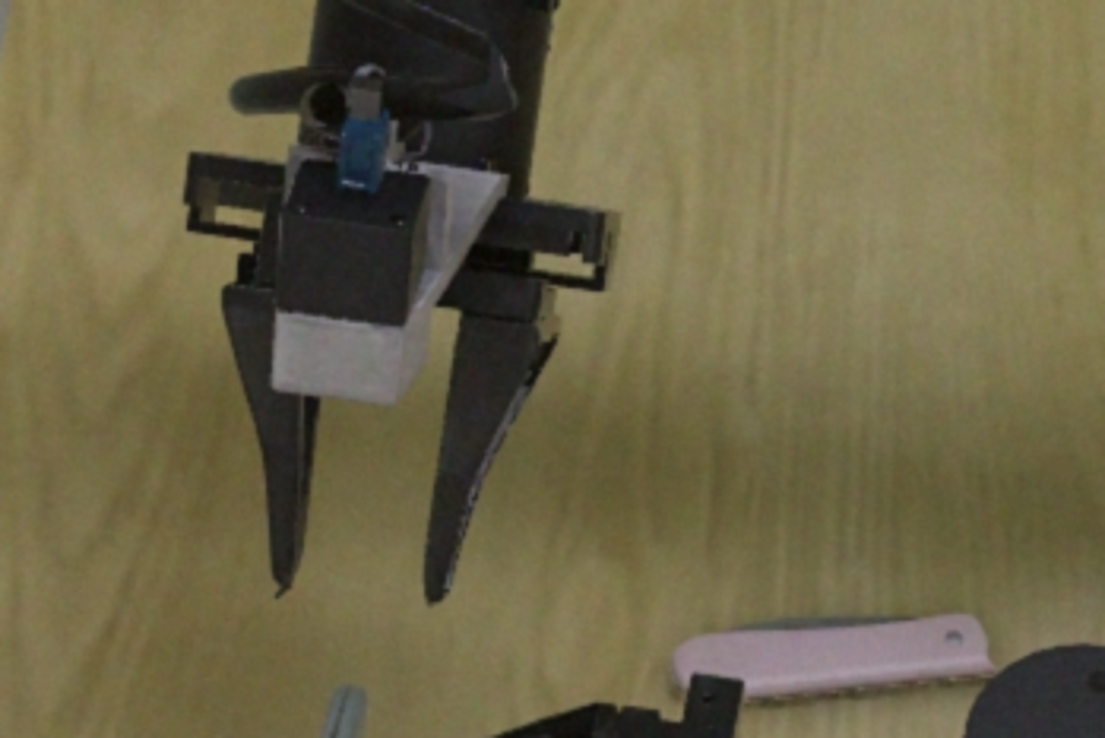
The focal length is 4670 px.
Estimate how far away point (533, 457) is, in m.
1.373
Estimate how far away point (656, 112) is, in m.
1.440
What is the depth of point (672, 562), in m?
1.358
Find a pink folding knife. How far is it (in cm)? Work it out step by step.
Position in the image: (853, 647)
Endpoints: (671, 670), (987, 636)
Apparent size = sqrt((987 - 671)**2 + (670 - 636)**2) = 318 px
Physical size ~ 9.2 cm
Distance = focal length * physical size / apparent size = 4670 * 9.2 / 318 = 135.1 cm
